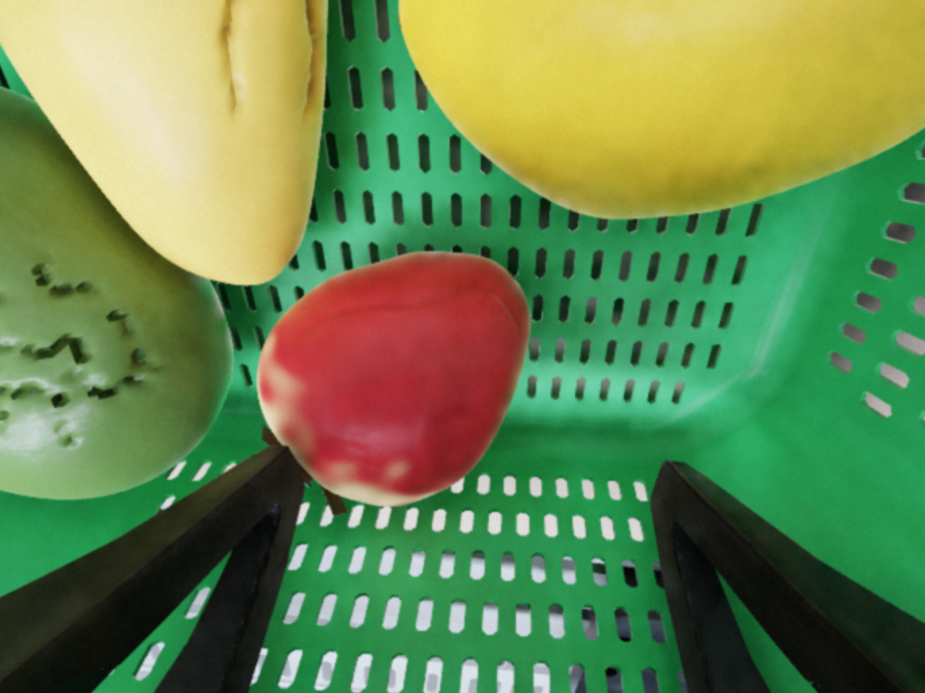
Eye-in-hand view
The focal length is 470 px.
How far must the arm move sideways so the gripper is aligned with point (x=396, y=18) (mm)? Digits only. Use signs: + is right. -17
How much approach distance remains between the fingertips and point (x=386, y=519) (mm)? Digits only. 43
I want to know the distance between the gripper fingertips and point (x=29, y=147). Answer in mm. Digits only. 99
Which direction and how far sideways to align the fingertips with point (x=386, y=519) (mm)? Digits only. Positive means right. -38
